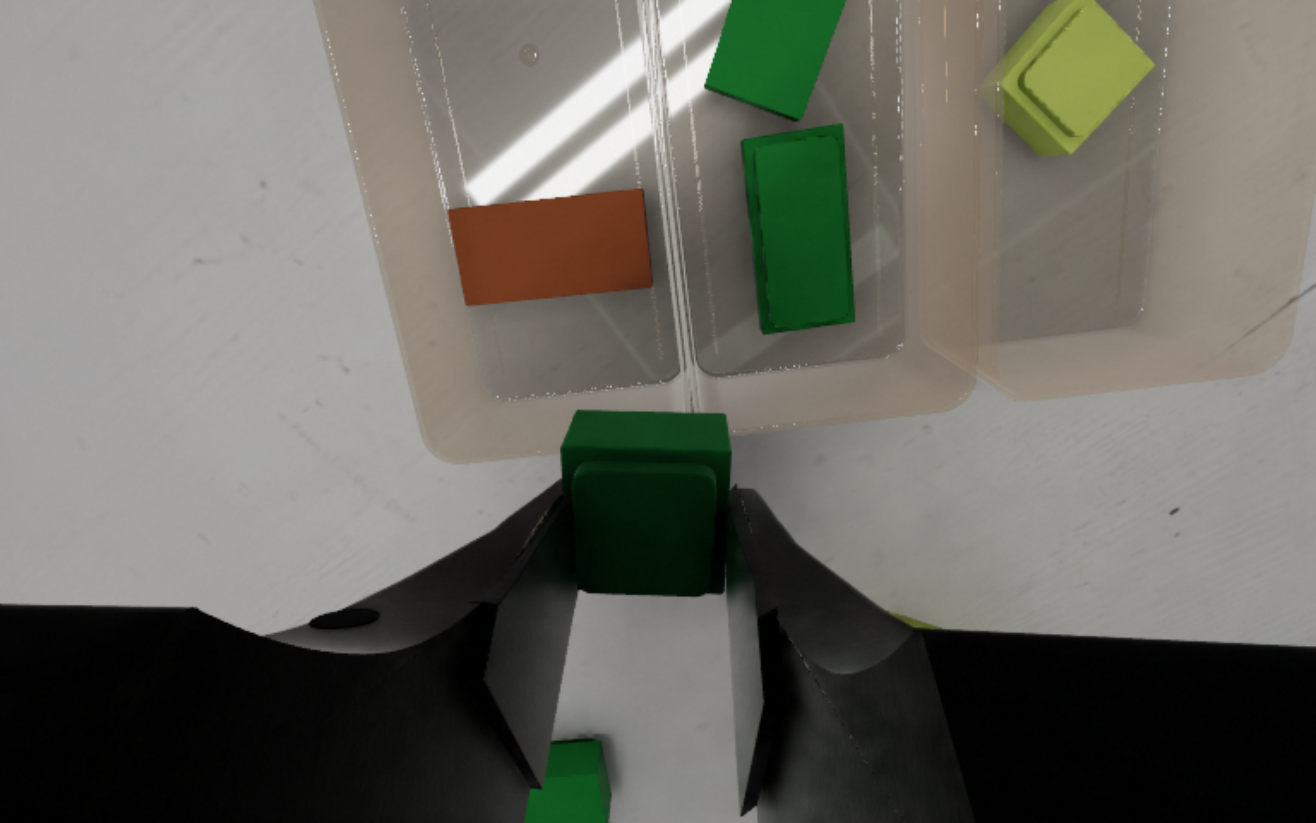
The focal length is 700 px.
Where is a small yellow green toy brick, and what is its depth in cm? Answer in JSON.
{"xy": [1064, 43], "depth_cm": 19.9}
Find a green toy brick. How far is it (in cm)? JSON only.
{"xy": [783, 198], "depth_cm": 22.2}
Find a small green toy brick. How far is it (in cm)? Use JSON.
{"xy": [646, 535], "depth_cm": 13.0}
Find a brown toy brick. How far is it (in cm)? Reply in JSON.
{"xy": [538, 235], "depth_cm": 22.9}
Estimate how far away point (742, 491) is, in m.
0.140
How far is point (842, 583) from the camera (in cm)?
9.1
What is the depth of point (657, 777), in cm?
32.3
